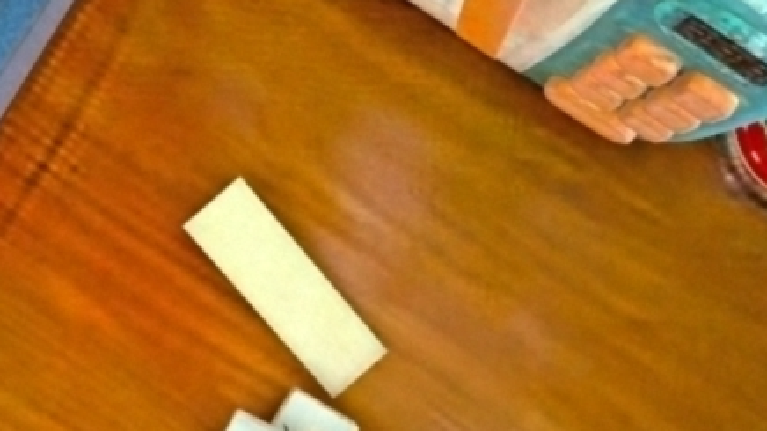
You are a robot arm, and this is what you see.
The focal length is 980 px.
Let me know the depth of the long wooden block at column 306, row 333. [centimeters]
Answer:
38.4 cm.
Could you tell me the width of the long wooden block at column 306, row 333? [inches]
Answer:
1.1 in.
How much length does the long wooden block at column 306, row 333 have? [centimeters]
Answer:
9.1 cm.
